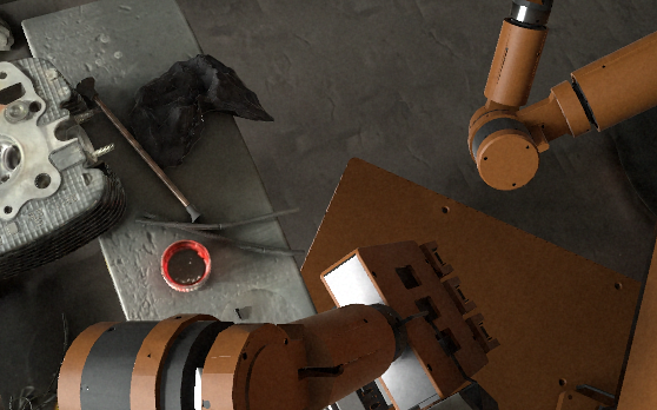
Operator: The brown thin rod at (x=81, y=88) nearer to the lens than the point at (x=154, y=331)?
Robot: No
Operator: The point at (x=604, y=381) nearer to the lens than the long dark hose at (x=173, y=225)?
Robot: No
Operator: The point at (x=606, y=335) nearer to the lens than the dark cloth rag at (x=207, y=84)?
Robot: No
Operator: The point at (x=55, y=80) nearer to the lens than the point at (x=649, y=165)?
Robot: Yes
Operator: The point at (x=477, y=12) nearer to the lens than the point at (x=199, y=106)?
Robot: No
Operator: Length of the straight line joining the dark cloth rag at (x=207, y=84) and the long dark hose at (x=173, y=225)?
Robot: 15.9 cm
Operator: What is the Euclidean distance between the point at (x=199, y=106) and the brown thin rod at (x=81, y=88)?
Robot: 12.2 cm
